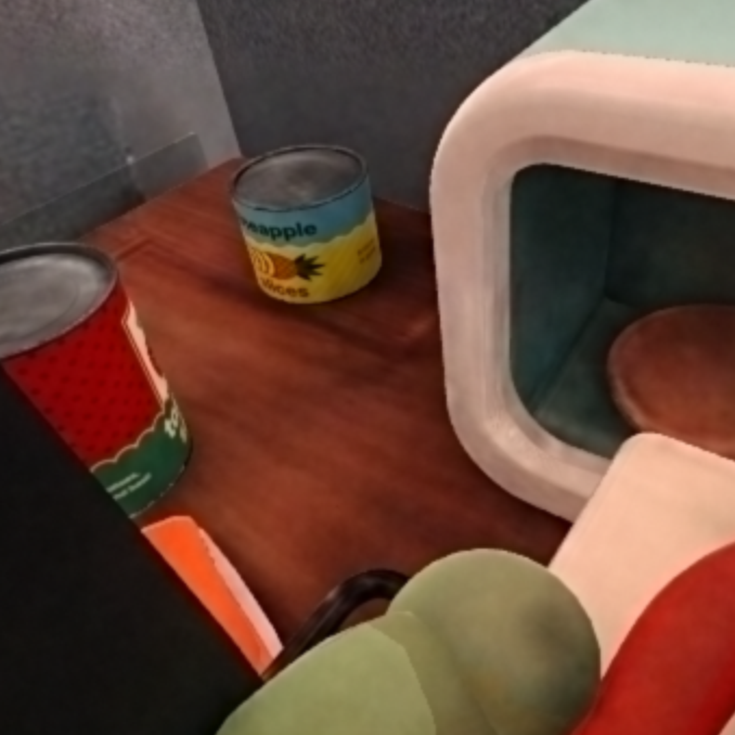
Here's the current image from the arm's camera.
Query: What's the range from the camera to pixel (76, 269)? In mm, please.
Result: ~246 millimeters
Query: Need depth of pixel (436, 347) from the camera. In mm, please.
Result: ~307 millimeters
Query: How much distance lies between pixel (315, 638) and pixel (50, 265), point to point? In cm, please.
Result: ~16 centimeters
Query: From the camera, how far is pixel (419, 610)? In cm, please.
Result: ~5 centimeters
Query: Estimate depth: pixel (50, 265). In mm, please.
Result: ~250 millimeters
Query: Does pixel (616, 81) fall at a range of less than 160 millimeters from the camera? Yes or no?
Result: yes
